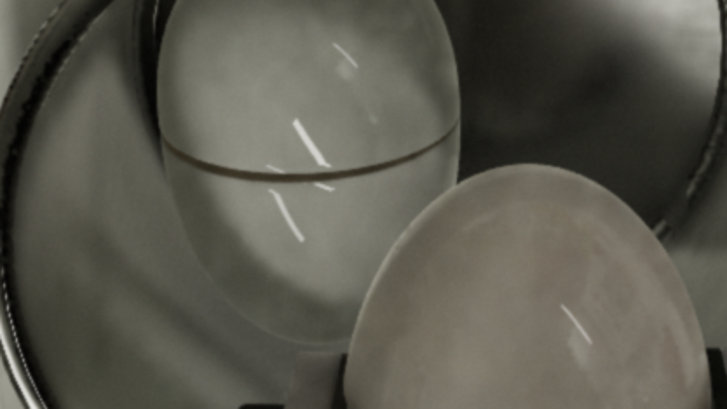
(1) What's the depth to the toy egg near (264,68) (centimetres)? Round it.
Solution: Roughly 20 centimetres
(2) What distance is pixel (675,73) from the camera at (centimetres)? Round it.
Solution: Roughly 24 centimetres
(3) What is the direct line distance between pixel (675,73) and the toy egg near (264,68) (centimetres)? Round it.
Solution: Roughly 7 centimetres
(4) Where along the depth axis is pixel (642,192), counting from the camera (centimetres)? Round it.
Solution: Roughly 25 centimetres
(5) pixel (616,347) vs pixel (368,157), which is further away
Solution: Pixel (368,157)
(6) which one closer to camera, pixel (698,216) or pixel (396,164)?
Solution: Pixel (396,164)
